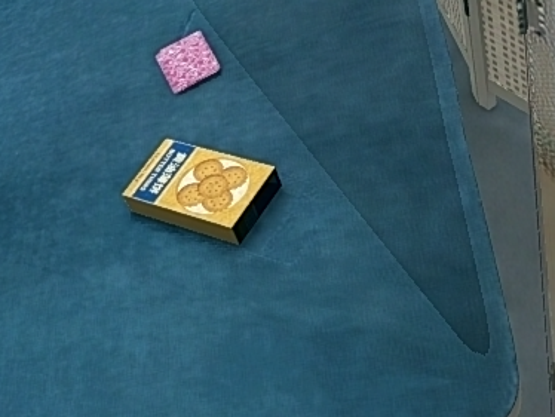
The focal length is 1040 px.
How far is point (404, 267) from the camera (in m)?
0.98
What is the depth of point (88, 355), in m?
1.07
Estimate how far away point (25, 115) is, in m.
1.34
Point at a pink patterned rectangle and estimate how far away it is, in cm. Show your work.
Pixel: (196, 64)
Edges: (167, 70), (210, 49)
Span in the image = √((210 - 167)² + (70 - 49)²) = 48 px
Actual span ≈ 5.7 cm
Depth = focal length · actual span / span in the image = 1040 · 5.7 / 48 = 123.5 cm
